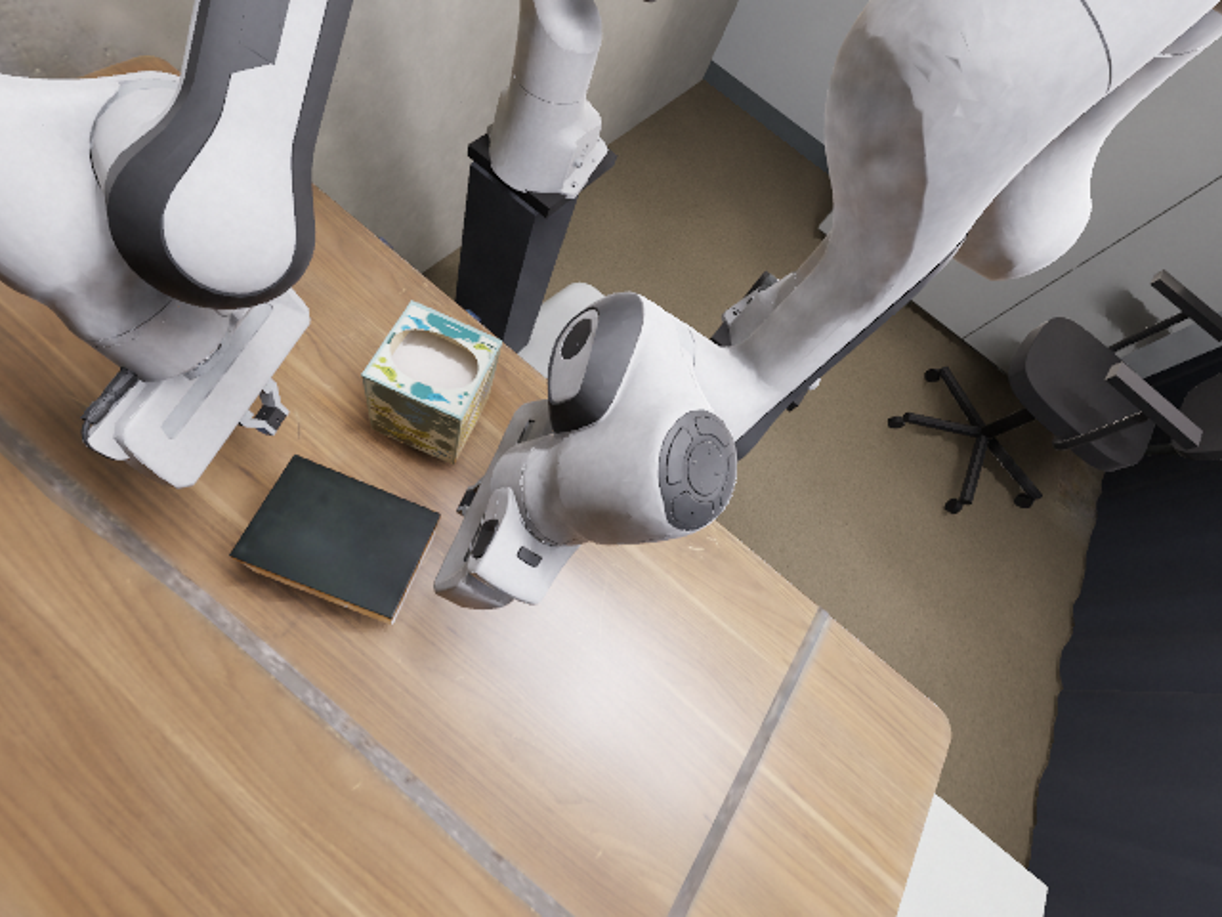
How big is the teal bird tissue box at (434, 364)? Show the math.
True size ~ 16.5 cm
Opposite edges: (400, 441), (455, 319)
Apparent size = sqrt((455 - 400)**2 + (441 - 319)**2) = 134 px
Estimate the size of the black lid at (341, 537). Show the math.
True size ~ 16.1 cm
Opposite edges: (261, 505), (417, 569)
Apparent size = sqrt((417 - 261)**2 + (569 - 505)**2) = 169 px
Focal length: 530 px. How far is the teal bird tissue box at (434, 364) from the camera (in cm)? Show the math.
Distance from the camera = focal length * true size / apparent size = 530 * 16.5 / 134 = 65.3 cm
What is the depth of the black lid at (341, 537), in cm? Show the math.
Distance from the camera = focal length * true size / apparent size = 530 * 16.1 / 169 = 50.5 cm
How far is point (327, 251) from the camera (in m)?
0.737
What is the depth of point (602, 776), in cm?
57.0
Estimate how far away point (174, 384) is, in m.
0.409
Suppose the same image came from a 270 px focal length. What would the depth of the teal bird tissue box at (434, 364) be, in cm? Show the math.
Distance from the camera = focal length * true size / apparent size = 270 * 16.5 / 134 = 33.2 cm
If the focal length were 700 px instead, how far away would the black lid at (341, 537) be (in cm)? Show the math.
Distance from the camera = focal length * true size / apparent size = 700 * 16.1 / 169 = 66.7 cm
